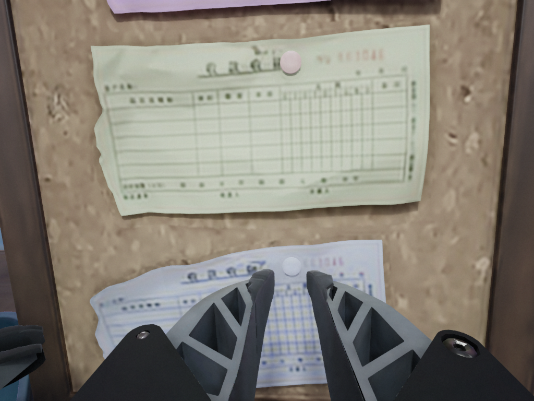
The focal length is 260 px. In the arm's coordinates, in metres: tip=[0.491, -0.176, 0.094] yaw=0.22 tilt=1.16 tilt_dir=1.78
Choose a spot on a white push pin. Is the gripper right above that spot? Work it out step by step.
White push pin: pixel (291, 264)
Spot straight below the gripper: (286, 355)
Gap right in the picture ≈ 0.004 m
Gap up in the picture ≈ 0.024 m
Picture right, in the arm's axes = (cos(yaw), sin(yaw)) = (cos(0.22), sin(0.22)) = (0.976, 0.218)
Picture up, in the arm's axes = (-sin(yaw), cos(yaw)) = (-0.218, 0.976)
Move = gap right × picture right + gap up × picture up = 0.004 × (0.976, 0.218) + 0.024 × (-0.218, 0.976) = (-0.001, 0.024) m
New position = tip + move = (0.491, -0.176) + (-0.001, 0.024) = (0.490, -0.152) m
Length of the move = √((-0.001)² + 0.024²) = 0.024 m
Lined up (within 0.02 m)? 0.024 ≥ 0.02, so no
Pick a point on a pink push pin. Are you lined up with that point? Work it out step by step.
Pink push pin: pixel (290, 58)
Spot straight below the gripper: (286, 355)
Gap right in the picture ≈ 0.006 m
Gap up in the picture ≈ 0.070 m
Picture right, in the arm's axes = (cos(yaw), sin(yaw)) = (cos(0.22), sin(0.22)) = (0.976, 0.218)
Picture up, in the arm's axes = (-sin(yaw), cos(yaw)) = (-0.218, 0.976)
Move = gap right × picture right + gap up × picture up = 0.006 × (0.976, 0.218) + 0.070 × (-0.218, 0.976) = (-0.009, 0.070) m
New position = tip + move = (0.491, -0.176) + (-0.009, 0.070) = (0.482, -0.106) m
Length of the move = √((-0.009)² + 0.070²) = 0.071 m
Lined up (within 0.02 m)? 0.071 ≥ 0.02, so no
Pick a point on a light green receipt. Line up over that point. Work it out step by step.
Light green receipt: pixel (313, 154)
Spot straight below the gripper: (286, 355)
Gap right in the picture ≈ 0.016 m
Gap up in the picture ≈ 0.050 m
Picture right, in the arm's axes = (cos(yaw), sin(yaw)) = (cos(0.22), sin(0.22)) = (0.976, 0.218)
Picture up, in the arm's axes = (-sin(yaw), cos(yaw)) = (-0.218, 0.976)
Move = gap right × picture right + gap up × picture up = 0.016 × (0.976, 0.218) + 0.050 × (-0.218, 0.976) = (0.005, 0.052) m
New position = tip + move = (0.491, -0.176) + (0.005, 0.052) = (0.496, -0.124) m
Length of the move = √(0.005² + 0.052²) = 0.052 m
Already lined up (within 0.02 m)? 0.052 ≥ 0.02, so no
